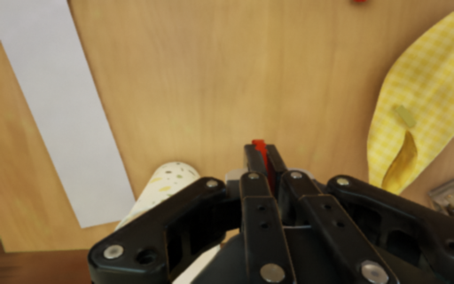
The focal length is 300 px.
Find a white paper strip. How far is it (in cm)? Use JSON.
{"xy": [48, 65], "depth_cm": 28.6}
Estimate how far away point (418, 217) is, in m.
0.101
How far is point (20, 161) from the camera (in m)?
0.322
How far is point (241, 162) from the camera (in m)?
0.339
